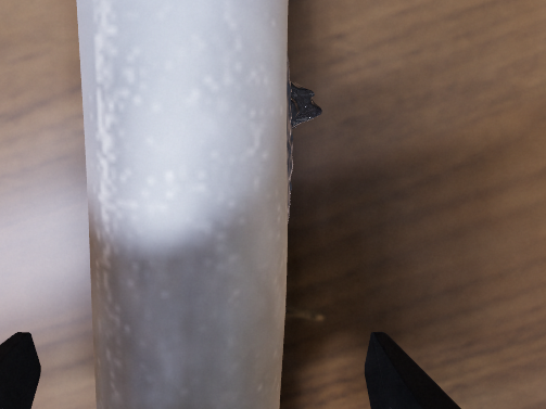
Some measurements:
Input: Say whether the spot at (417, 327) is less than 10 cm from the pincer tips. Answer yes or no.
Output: yes
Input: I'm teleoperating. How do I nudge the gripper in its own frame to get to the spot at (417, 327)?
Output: 6.4 cm to the right, 1.9 cm down and 2.3 cm forward
